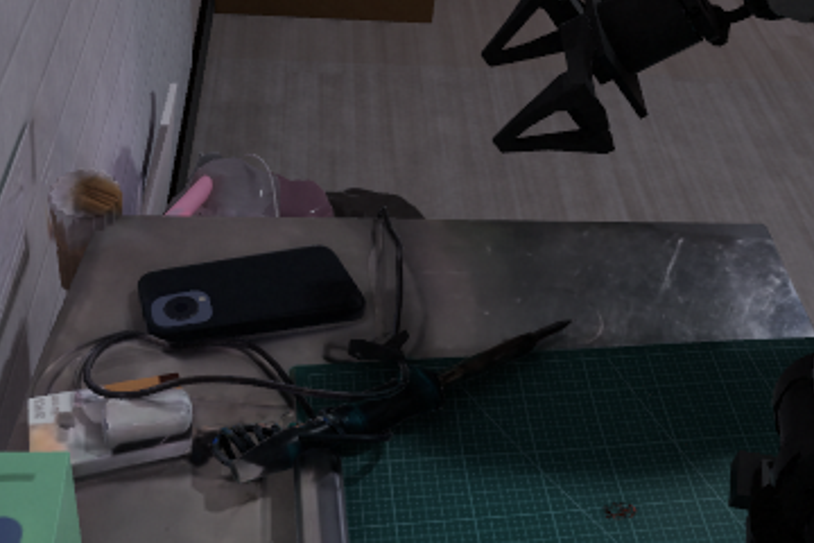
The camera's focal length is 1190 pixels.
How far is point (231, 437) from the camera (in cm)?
78.5
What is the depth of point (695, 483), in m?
0.833
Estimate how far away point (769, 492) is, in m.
0.546
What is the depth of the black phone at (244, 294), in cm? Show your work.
Actual span ≈ 16.0 cm
Edge pixels: (142, 309), (352, 279)
Span in the image = √((352 - 142)² + (309 - 279)²) = 212 px
Distance from the camera = focal length × actual span / span in the image = 1190 × 16.0 / 212 = 89.8 cm
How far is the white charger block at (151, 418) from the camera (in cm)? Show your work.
Actual span ≈ 5.6 cm
Edge pixels: (102, 425), (191, 414)
Span in the image = √((191 - 102)² + (425 - 414)²) = 90 px
Distance from the camera = focal length × actual span / span in the image = 1190 × 5.6 / 90 = 74.0 cm
